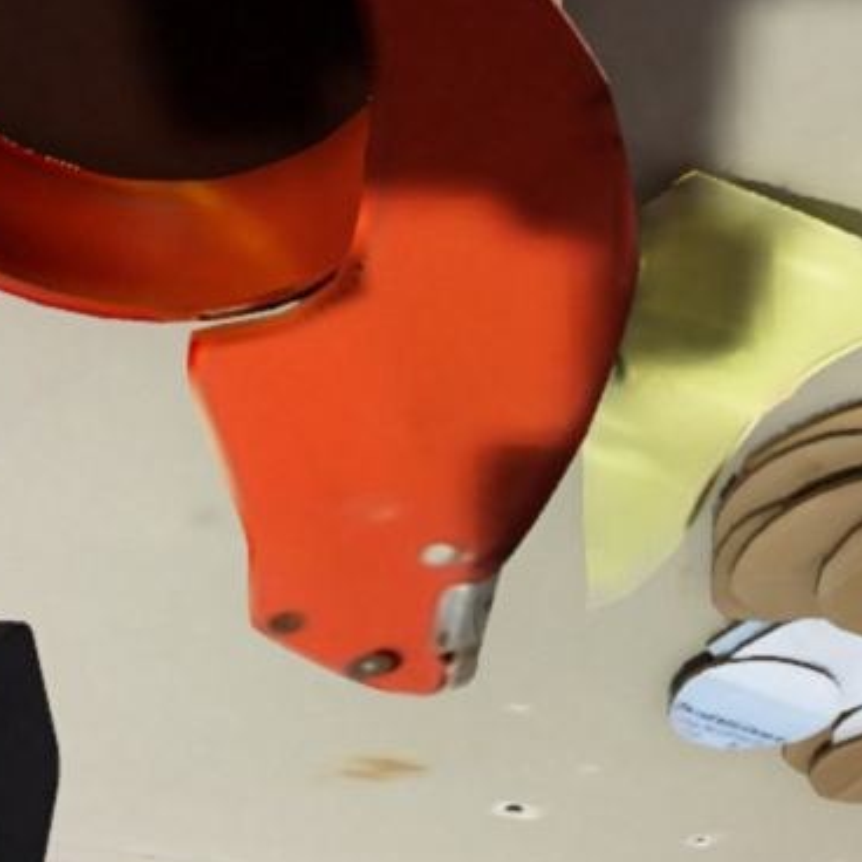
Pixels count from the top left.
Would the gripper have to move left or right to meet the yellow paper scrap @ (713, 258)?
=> The answer is right.
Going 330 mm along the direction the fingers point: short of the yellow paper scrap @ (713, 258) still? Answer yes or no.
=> no
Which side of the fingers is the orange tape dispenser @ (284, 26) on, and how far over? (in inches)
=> That's 1.0 in to the left.
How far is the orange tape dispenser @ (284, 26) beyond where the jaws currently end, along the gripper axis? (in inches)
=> Around 3.9 in to go.
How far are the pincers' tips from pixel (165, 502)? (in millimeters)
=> It's 190 mm.
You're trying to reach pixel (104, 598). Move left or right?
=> Left, I think.
